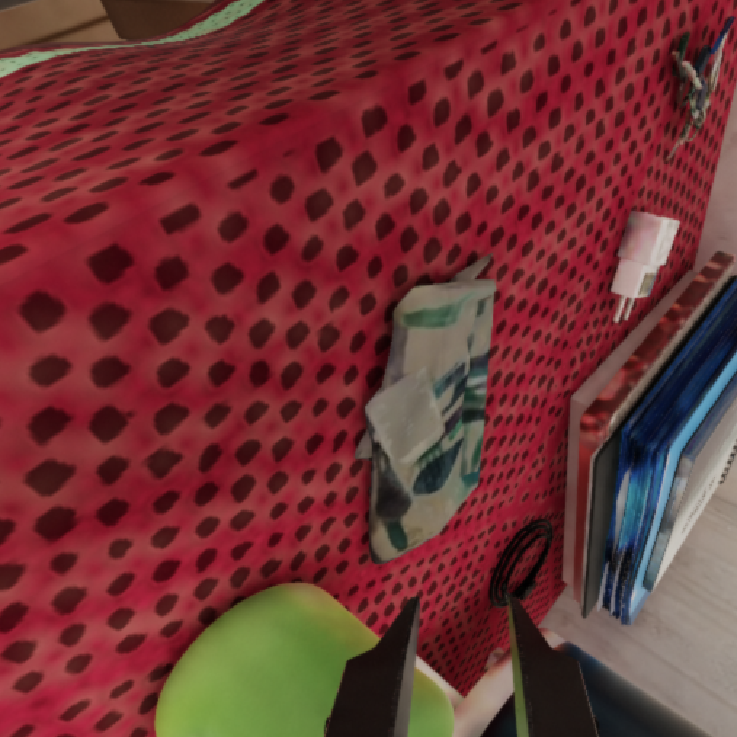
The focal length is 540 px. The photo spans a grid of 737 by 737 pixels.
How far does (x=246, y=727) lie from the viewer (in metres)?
0.171

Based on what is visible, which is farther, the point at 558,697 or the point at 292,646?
the point at 292,646

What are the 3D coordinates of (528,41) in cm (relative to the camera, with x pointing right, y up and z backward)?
(6.5, 12.1, -21.8)

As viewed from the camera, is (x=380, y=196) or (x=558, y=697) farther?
(x=380, y=196)

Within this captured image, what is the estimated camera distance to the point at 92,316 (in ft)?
0.486

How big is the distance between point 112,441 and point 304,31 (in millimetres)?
197

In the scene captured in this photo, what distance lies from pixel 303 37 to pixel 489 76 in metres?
0.086

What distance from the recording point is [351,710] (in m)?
0.101

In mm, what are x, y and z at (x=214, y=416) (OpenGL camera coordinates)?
(-45, -17, -180)

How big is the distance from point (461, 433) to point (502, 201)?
0.364ft

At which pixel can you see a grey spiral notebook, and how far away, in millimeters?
(708, 431), 356 millimeters

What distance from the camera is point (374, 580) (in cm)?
27.8

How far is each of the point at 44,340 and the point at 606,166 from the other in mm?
274

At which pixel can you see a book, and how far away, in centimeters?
(649,337), 38.6 centimeters

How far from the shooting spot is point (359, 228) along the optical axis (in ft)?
0.635

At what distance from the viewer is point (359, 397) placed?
0.728 feet

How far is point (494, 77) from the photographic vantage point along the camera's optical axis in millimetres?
213

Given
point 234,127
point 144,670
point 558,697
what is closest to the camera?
point 558,697

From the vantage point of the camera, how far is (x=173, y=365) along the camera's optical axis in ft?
0.543
